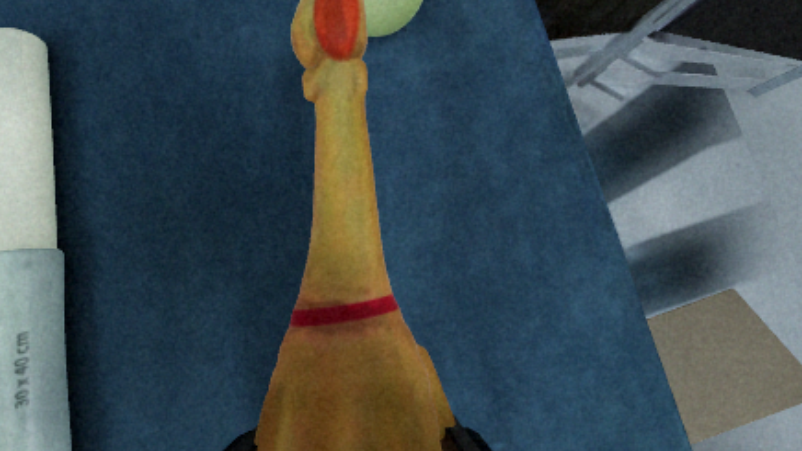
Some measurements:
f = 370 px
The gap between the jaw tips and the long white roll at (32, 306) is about 23 cm.
